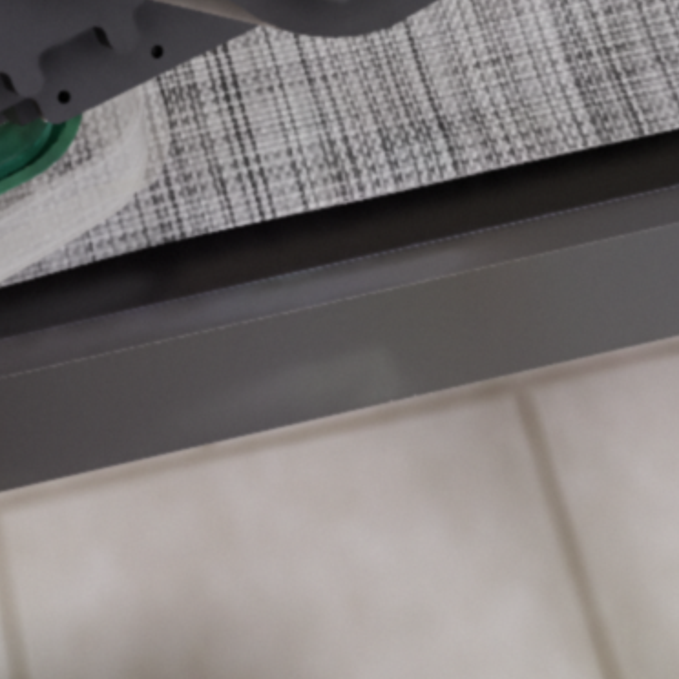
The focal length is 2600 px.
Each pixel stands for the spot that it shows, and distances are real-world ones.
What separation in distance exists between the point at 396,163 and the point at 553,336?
92 millimetres

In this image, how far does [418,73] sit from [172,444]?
0.422 ft

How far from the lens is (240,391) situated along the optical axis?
0.700m

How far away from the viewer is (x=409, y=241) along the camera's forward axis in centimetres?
63.9

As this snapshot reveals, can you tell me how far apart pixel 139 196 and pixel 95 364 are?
5.2cm

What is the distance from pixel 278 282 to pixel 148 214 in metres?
0.036

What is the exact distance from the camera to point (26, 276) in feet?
2.086

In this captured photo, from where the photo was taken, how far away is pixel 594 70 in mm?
659

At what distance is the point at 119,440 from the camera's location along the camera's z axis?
27.84 inches

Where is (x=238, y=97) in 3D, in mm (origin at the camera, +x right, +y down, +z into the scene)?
(-26, -61, 659)

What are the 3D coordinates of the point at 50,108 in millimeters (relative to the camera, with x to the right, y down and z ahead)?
(-53, -42, 473)

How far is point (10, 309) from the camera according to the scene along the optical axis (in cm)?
63.5

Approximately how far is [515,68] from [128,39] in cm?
20.8

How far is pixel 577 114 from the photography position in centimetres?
65.2

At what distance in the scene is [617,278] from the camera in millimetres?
696

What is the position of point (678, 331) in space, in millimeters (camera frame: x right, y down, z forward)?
(94, -2, 726)

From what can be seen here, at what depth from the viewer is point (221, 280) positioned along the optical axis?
2.087 feet

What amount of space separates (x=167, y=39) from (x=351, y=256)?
164 mm
